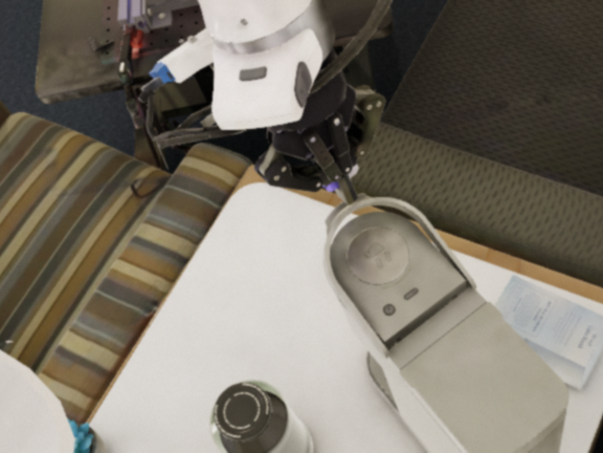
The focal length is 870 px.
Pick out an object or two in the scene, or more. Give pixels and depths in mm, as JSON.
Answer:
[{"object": "gray coffee maker", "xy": [423, 299], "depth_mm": 826}]

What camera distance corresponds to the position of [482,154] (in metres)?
1.535

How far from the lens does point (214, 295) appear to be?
4.035 feet

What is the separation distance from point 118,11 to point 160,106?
78.1 cm

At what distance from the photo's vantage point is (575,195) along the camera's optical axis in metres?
1.252

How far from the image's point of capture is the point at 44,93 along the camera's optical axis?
1.420 metres

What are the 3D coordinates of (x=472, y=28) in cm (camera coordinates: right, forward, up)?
(33.2, 167.5, 38.3)

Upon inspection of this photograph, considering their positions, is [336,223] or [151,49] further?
[151,49]

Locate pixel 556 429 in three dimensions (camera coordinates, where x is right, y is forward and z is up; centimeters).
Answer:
(23.7, 79.9, -18.8)

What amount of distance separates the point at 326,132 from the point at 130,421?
60.1cm

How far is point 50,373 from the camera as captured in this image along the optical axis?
1.279 metres

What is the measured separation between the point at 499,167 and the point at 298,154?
0.647 meters

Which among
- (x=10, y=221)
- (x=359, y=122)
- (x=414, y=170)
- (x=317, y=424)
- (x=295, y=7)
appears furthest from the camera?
(x=10, y=221)

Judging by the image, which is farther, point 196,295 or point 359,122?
point 196,295

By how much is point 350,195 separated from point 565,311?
14.96 inches

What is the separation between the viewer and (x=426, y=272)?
0.837 meters

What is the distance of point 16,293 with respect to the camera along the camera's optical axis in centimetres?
159.2

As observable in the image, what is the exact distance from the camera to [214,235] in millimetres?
1279
